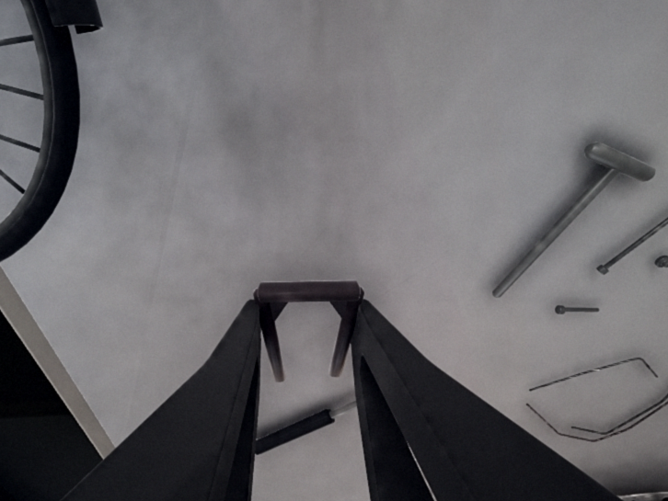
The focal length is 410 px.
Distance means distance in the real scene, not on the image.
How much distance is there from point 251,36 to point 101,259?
7.9cm

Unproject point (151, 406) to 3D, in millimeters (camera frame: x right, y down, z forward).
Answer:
(-80, 68, 163)

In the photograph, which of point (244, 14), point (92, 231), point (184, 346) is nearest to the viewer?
point (244, 14)

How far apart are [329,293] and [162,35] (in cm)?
7.0

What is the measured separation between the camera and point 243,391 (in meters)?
0.07

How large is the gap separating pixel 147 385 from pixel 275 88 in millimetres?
126

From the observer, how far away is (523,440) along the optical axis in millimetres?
57

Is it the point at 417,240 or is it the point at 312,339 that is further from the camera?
the point at 312,339

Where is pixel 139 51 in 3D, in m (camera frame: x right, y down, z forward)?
(-0.045, -0.045, 0.090)

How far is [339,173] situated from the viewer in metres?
0.11

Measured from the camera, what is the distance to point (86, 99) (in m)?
0.09

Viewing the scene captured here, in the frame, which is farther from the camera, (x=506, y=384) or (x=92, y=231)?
(x=506, y=384)

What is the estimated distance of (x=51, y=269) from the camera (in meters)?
0.12

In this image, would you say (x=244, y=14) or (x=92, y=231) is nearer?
(x=244, y=14)

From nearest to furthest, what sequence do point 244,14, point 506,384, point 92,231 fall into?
point 244,14, point 92,231, point 506,384

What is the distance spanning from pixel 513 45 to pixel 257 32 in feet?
0.19

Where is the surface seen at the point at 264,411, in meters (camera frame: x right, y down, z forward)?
(-0.031, 0.072, 0.173)

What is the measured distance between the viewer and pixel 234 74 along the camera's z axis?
0.10m

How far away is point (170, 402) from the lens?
0.06 m

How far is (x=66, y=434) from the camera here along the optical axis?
0.70 m

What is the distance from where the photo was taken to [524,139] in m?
0.12

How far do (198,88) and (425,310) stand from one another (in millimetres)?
102

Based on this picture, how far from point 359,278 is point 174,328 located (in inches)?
2.69
